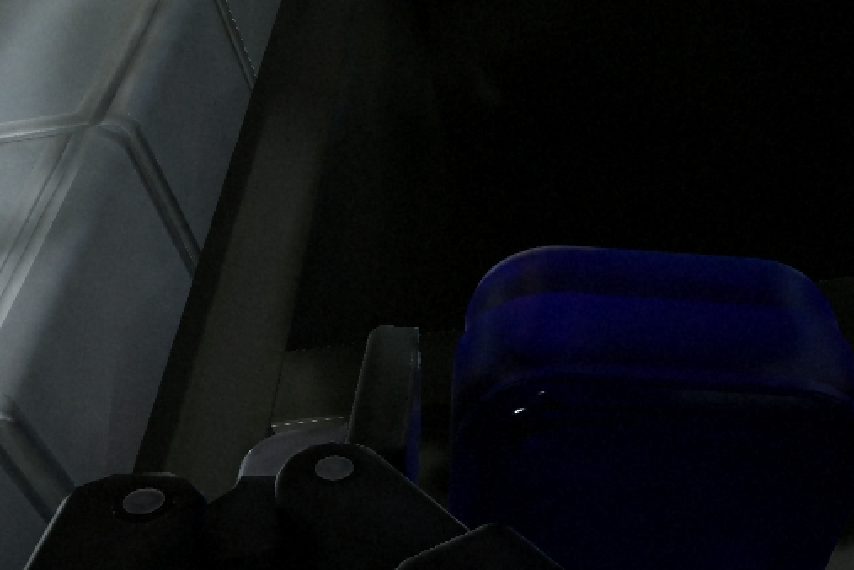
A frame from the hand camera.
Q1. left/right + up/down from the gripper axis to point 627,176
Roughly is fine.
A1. right by 0.04 m / down by 0.06 m

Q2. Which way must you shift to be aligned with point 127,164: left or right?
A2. left

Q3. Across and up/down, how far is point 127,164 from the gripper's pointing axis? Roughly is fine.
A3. left by 0.10 m / up by 0.02 m

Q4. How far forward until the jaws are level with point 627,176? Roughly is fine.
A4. 0.30 m

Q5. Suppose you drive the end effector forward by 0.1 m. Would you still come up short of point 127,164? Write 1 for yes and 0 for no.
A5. 0

